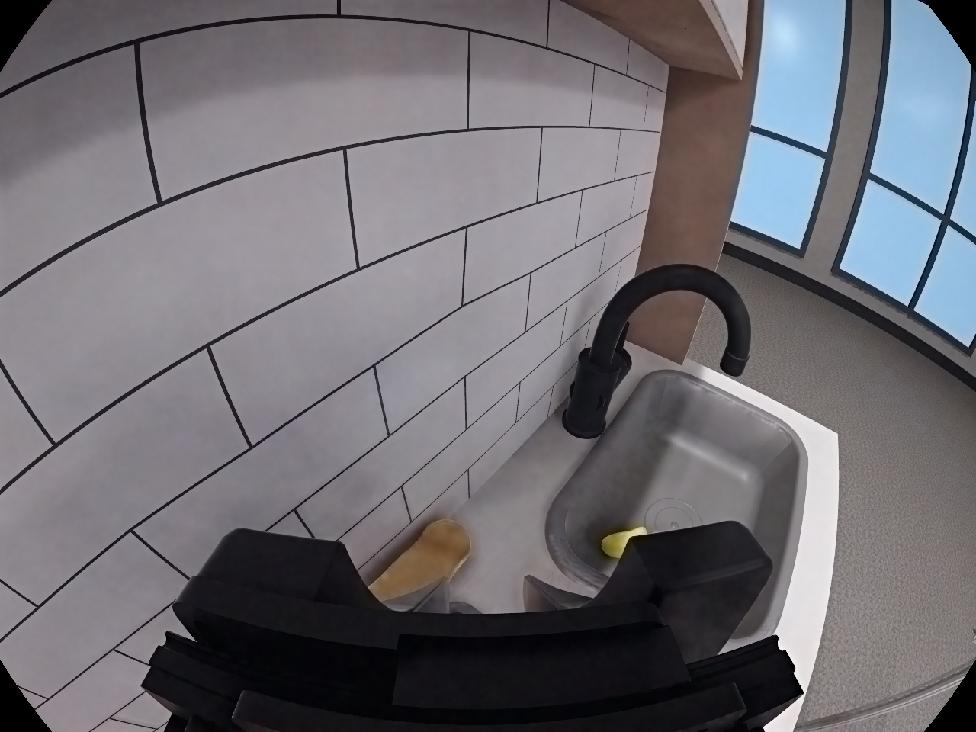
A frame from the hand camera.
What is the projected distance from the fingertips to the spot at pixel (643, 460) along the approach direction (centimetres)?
20.1 centimeters.
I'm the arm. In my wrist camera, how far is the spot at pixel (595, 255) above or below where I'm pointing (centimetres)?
Up: 11.6 centimeters.
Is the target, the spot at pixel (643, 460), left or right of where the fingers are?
Right.
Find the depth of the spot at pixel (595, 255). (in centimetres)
25.9 centimeters.
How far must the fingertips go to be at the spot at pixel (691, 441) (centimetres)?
31.3 centimeters.
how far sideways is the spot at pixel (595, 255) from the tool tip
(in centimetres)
Right: 7.9 centimeters.
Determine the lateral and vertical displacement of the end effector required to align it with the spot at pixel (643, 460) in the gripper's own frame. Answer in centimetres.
Right: 15.8 centimeters; down: 7.9 centimeters.
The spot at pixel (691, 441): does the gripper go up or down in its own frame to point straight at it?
Down.
